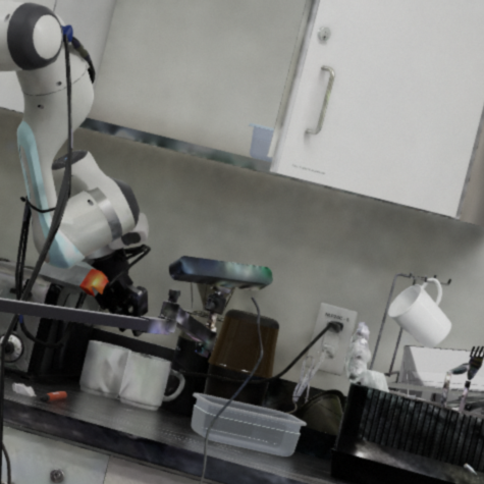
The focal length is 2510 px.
> Exceeds 0.045 m in width: the white cup located at x=149, y=392? Return a boolean.
True
> how far away is the white cup located at x=149, y=392 from the camera in this shot
(Unit: m)
About 4.41 m.
